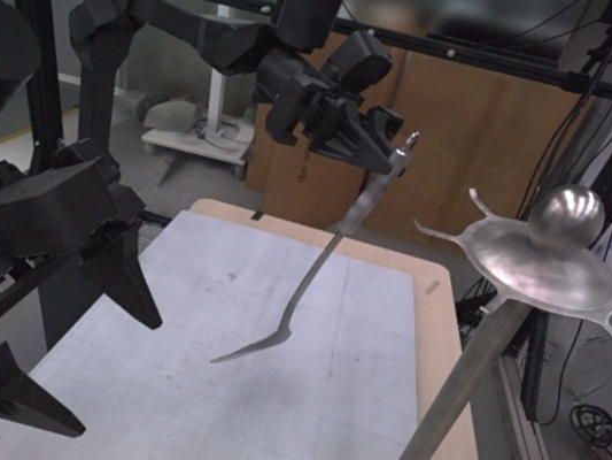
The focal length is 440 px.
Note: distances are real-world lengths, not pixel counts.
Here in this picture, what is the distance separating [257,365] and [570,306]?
1.610 ft

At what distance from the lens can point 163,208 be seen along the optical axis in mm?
2134

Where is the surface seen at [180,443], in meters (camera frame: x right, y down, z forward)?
(-0.149, 0.252, 0.512)

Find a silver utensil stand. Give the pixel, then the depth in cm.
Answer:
(560, 266), 22.4 cm

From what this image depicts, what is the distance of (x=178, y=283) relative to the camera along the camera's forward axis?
2.426 feet

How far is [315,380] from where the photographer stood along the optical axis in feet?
2.077

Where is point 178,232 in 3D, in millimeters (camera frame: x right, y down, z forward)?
(-255, 6, 862)

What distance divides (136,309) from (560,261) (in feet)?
0.889

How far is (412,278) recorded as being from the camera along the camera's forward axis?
0.935 metres

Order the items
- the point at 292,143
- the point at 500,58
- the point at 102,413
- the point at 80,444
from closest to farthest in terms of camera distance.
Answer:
the point at 292,143
the point at 80,444
the point at 102,413
the point at 500,58

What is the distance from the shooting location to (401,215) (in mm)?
2328

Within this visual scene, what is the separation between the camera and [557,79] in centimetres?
130.7

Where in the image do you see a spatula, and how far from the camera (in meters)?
(382, 182), 0.418 meters

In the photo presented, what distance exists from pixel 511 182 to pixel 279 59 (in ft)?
6.397

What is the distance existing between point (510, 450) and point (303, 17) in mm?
1448

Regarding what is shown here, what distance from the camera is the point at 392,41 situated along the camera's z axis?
1331 millimetres

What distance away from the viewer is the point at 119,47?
63.4cm

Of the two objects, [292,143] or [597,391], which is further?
[597,391]

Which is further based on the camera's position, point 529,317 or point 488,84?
point 488,84
